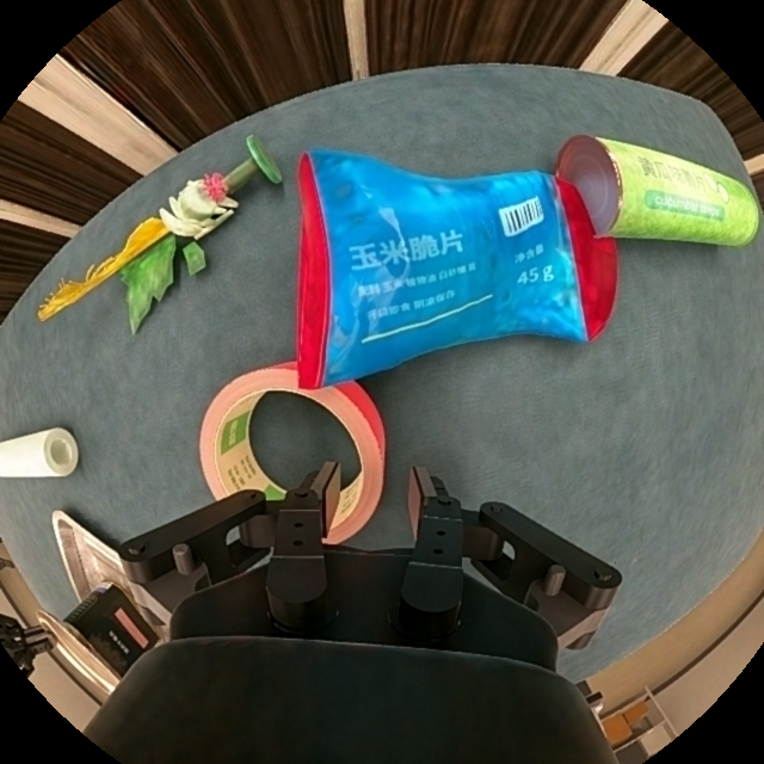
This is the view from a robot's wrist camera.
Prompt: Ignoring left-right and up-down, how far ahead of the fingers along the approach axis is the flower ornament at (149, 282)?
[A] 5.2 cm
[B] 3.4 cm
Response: [B]

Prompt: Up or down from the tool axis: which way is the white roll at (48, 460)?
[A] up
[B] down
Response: [B]

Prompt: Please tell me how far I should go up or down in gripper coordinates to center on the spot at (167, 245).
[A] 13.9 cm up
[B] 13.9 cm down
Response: [A]

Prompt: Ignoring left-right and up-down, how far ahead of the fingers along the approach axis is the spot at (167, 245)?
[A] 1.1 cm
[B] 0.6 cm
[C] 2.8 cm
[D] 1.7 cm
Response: [C]

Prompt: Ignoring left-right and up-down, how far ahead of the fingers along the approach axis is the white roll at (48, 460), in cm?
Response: 0.8 cm

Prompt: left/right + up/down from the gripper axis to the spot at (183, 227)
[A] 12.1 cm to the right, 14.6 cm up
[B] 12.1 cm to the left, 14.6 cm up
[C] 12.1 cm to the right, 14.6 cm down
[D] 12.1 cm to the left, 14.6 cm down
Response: [B]

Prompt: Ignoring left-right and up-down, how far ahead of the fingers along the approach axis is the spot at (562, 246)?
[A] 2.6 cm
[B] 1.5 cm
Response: [B]

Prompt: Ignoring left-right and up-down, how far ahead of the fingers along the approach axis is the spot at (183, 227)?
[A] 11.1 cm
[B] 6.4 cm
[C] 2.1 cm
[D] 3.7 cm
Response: [C]

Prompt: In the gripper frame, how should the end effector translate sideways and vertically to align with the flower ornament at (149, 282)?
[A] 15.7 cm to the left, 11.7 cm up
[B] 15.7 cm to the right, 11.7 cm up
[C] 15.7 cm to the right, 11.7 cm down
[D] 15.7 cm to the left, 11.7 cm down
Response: [A]

